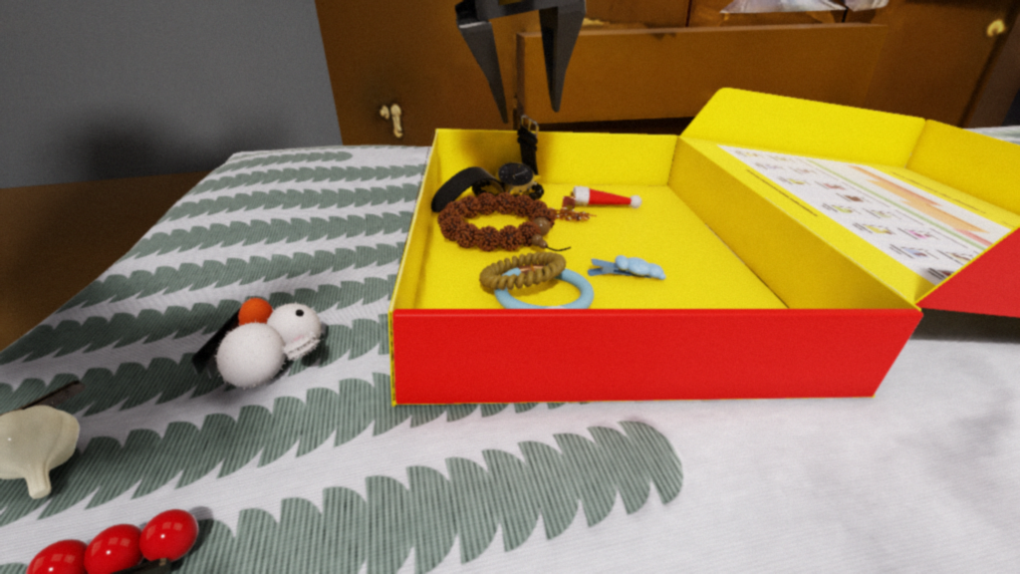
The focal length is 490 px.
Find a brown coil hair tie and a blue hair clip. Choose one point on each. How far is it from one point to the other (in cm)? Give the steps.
Brown coil hair tie: pixel (489, 274), depth ~ 33.1 cm
Blue hair clip: pixel (631, 268), depth ~ 35.9 cm
Offset in the image plane ~ 10.2 cm
Depth offset = 35.9 - 33.1 = 2.8 cm
Distance = sqrt(offset in the image plane**2 + depth offset**2) = sqrt(10.2**2 + 2.8**2) = 10.6 cm
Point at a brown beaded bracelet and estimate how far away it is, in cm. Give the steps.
Position in the image: (530, 229)
Opposite edges: (437, 222), (554, 221)
Size in the image = sqrt((554 - 437)**2 + (222 - 221)**2) = 117 px
True size ~ 10.0 cm
Distance from the camera = focal length * true size / size in the image = 490 * 10.0 / 117 = 41.9 cm
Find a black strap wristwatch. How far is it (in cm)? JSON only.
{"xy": [525, 178], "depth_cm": 50.4}
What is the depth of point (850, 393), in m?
0.264
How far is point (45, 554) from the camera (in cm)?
17.0
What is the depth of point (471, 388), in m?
0.245
